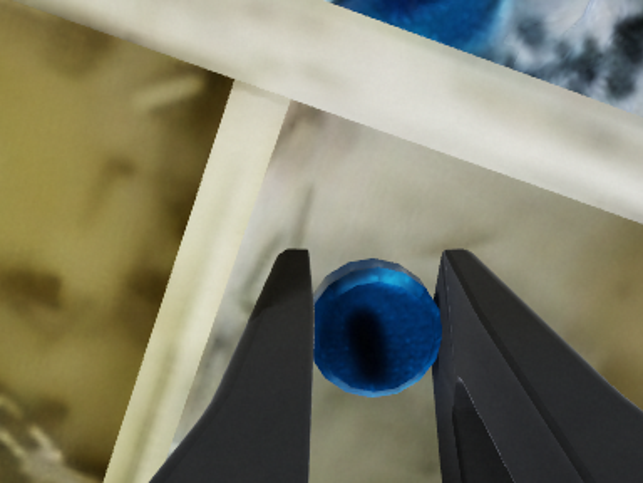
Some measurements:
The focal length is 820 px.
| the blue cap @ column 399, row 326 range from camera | 9.3 centimetres. |
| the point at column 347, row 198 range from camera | 10.0 centimetres. |
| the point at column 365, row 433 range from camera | 10.9 centimetres. |
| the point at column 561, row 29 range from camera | 7.9 centimetres. |
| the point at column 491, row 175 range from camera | 10.0 centimetres. |
